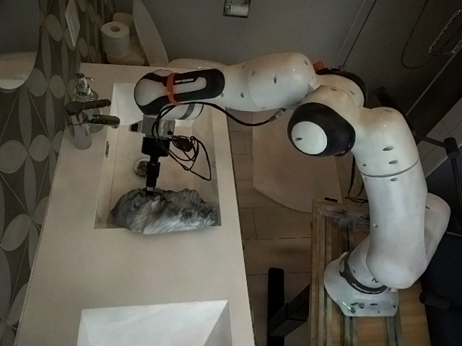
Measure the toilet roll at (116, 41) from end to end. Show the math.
Actual span ≈ 15.5 cm
Edges: (113, 21), (119, 57)
Apparent span = √((119 - 113)² + (57 - 21)²) = 36 px
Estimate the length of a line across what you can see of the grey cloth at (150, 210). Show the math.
Actual span ≈ 29.1 cm
Edges: (110, 210), (216, 210)
Apparent span = 216 - 110 = 106 px
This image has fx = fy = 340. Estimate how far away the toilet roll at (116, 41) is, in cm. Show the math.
Distance from the camera = focal length · actual span / apparent span = 340 · 15.5 / 36 = 146.4 cm
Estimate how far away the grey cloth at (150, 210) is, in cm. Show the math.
Distance from the camera = focal length · actual span / apparent span = 340 · 29.1 / 106 = 93.3 cm
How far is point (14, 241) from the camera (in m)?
0.70
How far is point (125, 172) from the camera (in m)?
1.12
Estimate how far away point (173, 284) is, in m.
0.81
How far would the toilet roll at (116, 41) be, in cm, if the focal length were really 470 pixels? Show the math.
Distance from the camera = focal length · actual span / apparent span = 470 · 15.5 / 36 = 202.4 cm
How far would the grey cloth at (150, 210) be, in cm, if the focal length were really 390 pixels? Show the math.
Distance from the camera = focal length · actual span / apparent span = 390 · 29.1 / 106 = 107.1 cm
